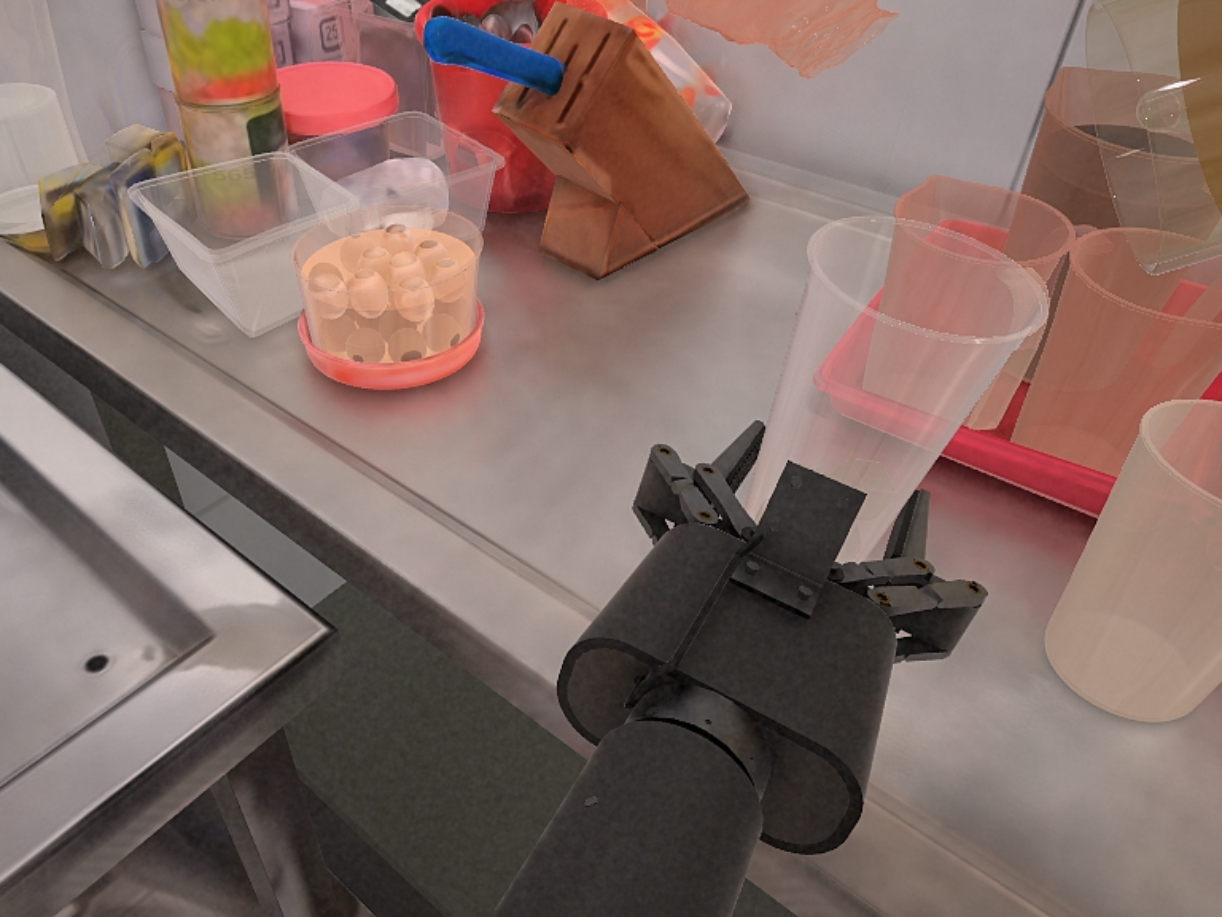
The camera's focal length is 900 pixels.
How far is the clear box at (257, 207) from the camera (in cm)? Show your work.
Physical size ~ 13.1 cm
Endpoints: (187, 278), (303, 162)
Size in the image = sqrt((303 - 187)**2 + (278 - 162)**2) = 164 px
Distance = focal length * physical size / size in the image = 900 * 13.1 / 164 = 71.9 cm
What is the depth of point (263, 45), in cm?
69.8
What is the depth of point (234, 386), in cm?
60.3
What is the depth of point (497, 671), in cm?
44.6
